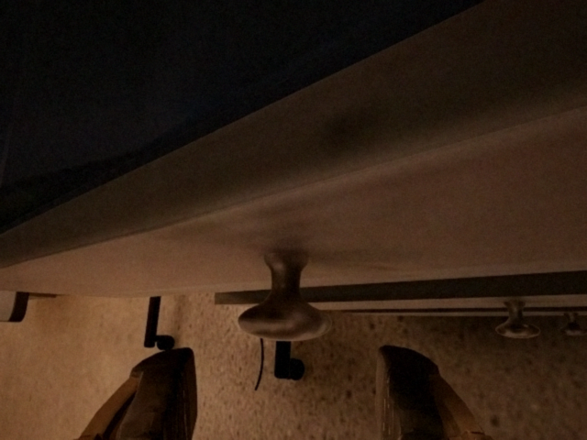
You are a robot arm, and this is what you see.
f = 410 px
Prompt: what's the real distance the point at 110,60 to the point at 344,29
No need to be exact. Spell it out.
Response: twenty-five centimetres

Prompt: the point at 44,247 further than 10 centimetres from cam
Reply YES or NO.
Response: YES

Prompt: Report the depth value at the point at 480,247. No need to be exact. Spell it out.
Response: eleven centimetres

